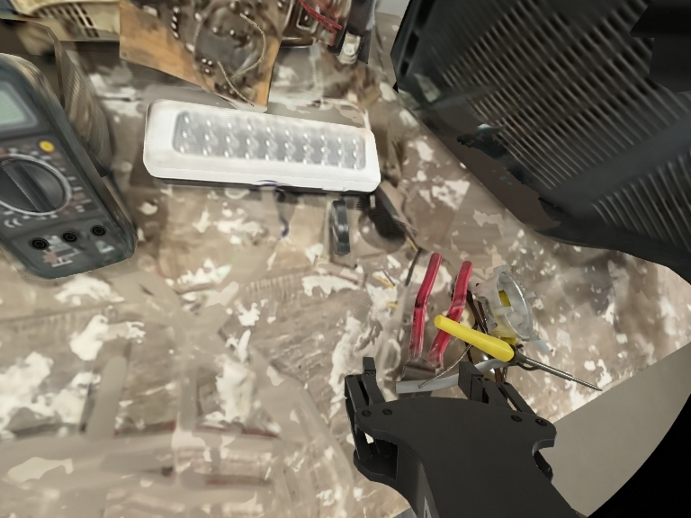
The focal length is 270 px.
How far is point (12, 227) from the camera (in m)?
0.195
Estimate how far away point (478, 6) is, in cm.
26.9
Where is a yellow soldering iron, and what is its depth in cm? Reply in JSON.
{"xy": [497, 348], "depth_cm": 29.5}
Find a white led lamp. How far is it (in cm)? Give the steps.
Location: (201, 141)
Endpoints: (145, 139), (378, 165)
Size in pixels = sqrt((378 - 145)^2 + (165 - 139)^2) = 234 px
Physical size: about 24.5 cm
Depth = focal length * physical size / size in pixels = 270 * 24.5 / 234 = 28.3 cm
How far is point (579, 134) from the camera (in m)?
0.289
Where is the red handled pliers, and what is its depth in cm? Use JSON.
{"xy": [422, 366], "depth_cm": 29.9}
